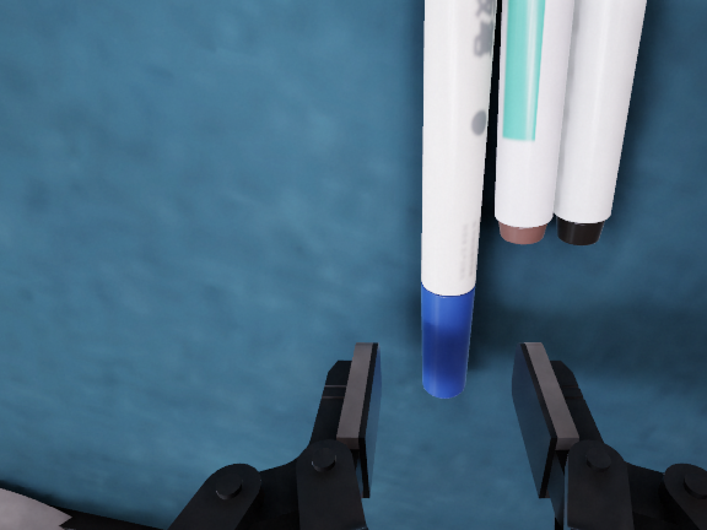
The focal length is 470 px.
**Question:** what's the forward distance to the blue-capped marker at [458, 82] from the fingertips along the gripper's axis
Give it in meters. Round it.
**Answer:** 0.01 m

**Question:** aim check on the white marker at [540, 60], tolerance 0.04 m
(yes/no)
**Answer:** No

**Question:** Which way is the surface at [289, 350] from the gripper, left or right?
**Answer:** Left

**Question:** How far must the arm move sideways so the gripper is aligned with the surface at [59, 88] (meters)? Round it.
**Answer:** Left 0.11 m

**Question:** How far is it, along the gripper's heading, from the fingertips to the white marker at [540, 60] (meters)? Round it.
**Answer:** 0.01 m

**Question:** Going 0.07 m along the direction the fingers point: short of the surface at [59, 88] still? (yes/no)
**Answer:** No

**Question:** Lining up with the blue-capped marker at [458, 82] — what's the left/right and up/down move for the gripper (meters)? Round it.
**Answer:** Right 0.00 m, up 0.08 m

**Question:** vertical offset, wrist-cam image, gripper line to the surface at [59, 88]
Give it in meters. Round it.
**Answer:** Up 0.08 m

